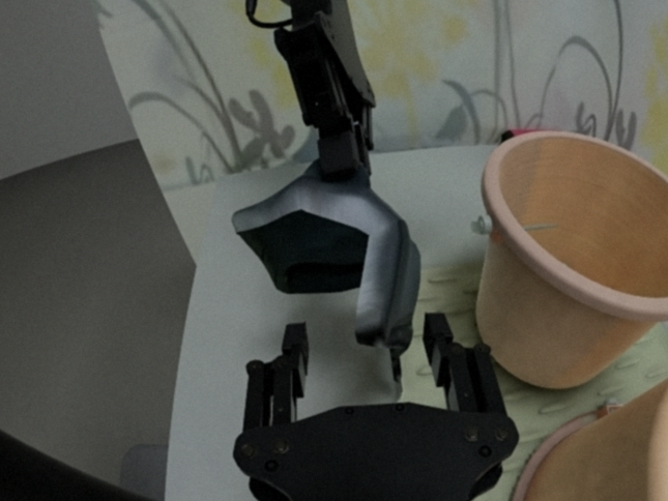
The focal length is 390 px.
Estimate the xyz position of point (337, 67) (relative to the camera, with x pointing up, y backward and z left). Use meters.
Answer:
(0.092, -0.180, -0.001)

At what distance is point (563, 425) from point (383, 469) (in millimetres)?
260

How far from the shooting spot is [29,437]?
38.23 inches

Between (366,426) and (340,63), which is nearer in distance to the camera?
(366,426)

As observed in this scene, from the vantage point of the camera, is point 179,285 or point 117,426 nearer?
point 117,426

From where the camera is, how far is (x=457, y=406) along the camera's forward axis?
121 millimetres

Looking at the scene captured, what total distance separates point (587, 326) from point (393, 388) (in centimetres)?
17.4

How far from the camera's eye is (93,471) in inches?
35.74

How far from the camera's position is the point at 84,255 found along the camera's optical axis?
5.218 ft

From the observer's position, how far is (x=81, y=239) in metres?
1.674

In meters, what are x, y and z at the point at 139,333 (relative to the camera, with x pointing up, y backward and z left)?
(-0.298, -1.265, 0.708)

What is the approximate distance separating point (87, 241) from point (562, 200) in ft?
6.431

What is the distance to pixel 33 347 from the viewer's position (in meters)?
1.241

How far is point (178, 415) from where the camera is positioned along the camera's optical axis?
31.4cm

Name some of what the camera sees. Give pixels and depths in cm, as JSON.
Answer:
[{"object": "peach bucket", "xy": [543, 225], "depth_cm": 34.8}]

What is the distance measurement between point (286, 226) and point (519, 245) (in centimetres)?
14.7

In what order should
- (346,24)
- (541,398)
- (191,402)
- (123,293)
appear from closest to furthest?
(346,24) < (541,398) < (191,402) < (123,293)

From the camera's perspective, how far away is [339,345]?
35.5 centimetres
